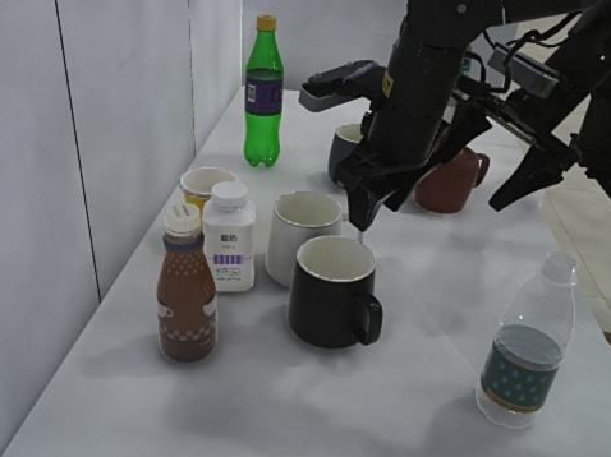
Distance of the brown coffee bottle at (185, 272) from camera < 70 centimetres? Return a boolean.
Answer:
true
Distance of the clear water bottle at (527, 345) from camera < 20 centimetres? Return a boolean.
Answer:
false
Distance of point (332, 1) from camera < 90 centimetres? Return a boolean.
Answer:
false
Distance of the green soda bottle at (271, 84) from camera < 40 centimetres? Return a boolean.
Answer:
false
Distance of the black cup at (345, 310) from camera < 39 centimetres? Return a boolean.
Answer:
false
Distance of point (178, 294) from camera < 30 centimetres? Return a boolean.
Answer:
false
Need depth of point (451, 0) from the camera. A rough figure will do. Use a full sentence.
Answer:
In this image, the depth of point (451, 0) is roughly 38 centimetres.
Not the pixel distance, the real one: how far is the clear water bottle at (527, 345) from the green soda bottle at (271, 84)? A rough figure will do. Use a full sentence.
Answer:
A string stretched from the clear water bottle at (527, 345) to the green soda bottle at (271, 84) would measure 55 centimetres.
